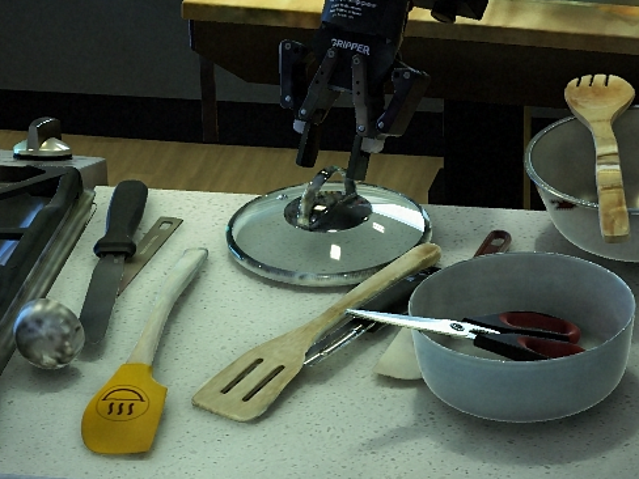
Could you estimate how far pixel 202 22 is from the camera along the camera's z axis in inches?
127.23

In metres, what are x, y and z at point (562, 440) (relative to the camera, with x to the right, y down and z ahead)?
(0.185, 0.153, 2.413)

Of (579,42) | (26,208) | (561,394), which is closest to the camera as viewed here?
(561,394)

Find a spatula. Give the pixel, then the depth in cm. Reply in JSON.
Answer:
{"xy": [125, 420], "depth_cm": 244.9}

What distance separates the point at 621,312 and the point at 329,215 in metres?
0.309

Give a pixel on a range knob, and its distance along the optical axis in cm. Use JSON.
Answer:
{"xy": [34, 149], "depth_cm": 282.1}

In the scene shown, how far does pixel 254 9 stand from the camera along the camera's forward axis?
10.489ft

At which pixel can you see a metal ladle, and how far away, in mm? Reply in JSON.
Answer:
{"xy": [56, 330], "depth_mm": 2507}

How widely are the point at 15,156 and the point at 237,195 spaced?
208 mm

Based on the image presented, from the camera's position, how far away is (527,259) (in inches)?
99.95

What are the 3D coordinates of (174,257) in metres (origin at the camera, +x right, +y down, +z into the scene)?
(-0.124, 0.015, 2.701)

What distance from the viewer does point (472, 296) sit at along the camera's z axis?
2.541 meters

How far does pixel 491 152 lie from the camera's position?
10.619ft

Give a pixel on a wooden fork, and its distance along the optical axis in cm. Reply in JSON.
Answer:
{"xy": [602, 102], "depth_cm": 274.0}

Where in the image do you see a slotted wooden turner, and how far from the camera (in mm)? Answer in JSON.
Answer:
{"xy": [292, 352], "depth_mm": 2514}

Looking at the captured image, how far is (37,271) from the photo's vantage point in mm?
2662

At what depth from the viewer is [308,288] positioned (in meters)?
2.641

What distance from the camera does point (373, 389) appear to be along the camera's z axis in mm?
2492

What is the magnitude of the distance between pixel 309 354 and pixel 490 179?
2.540 feet

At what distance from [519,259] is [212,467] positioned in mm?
319

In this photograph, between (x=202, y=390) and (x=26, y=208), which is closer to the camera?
(x=202, y=390)

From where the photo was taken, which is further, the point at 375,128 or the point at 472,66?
the point at 472,66

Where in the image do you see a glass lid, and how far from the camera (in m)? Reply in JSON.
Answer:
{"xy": [390, 221], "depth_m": 2.691}
